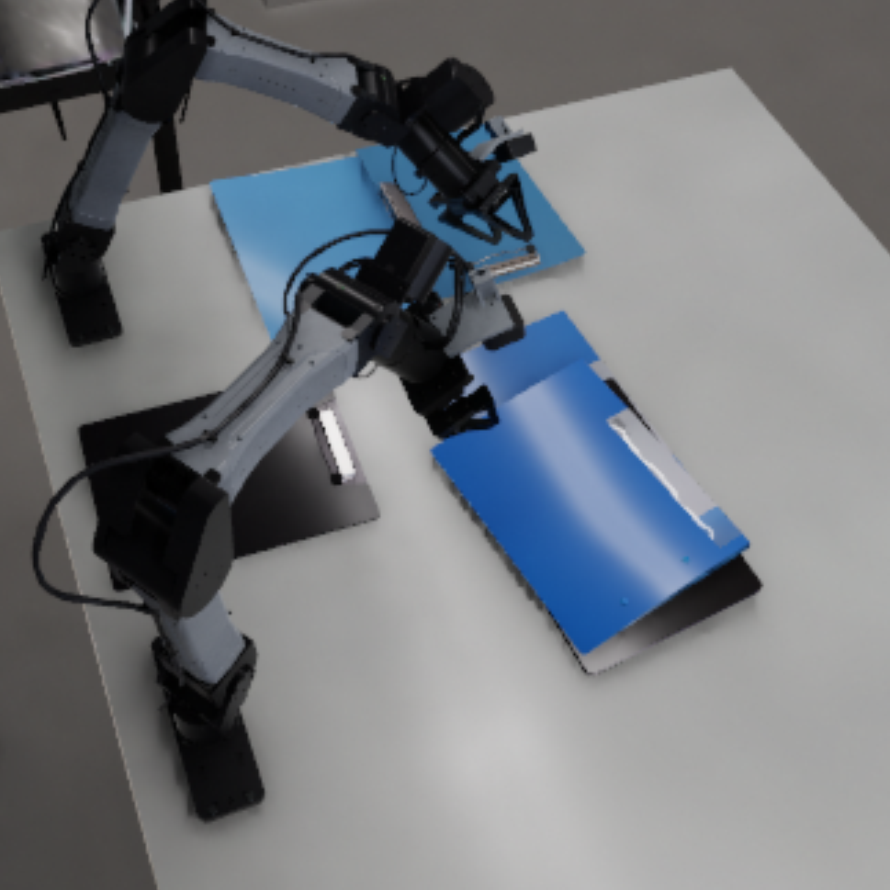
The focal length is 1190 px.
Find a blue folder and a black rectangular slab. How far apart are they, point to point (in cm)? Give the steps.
Blue folder: pixel (588, 524), depth ≈ 135.5 cm
Black rectangular slab: pixel (704, 593), depth ≈ 132.0 cm
Gap in the image plane ≈ 14.1 cm
Depth gap = 135.5 − 132.0 = 3.5 cm
Distance = √(gap in the image plane² + depth gap²) = √(14.1² + 3.5²) = 14.5 cm
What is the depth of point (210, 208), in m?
1.693
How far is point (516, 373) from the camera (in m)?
1.511
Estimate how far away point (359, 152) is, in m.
1.751
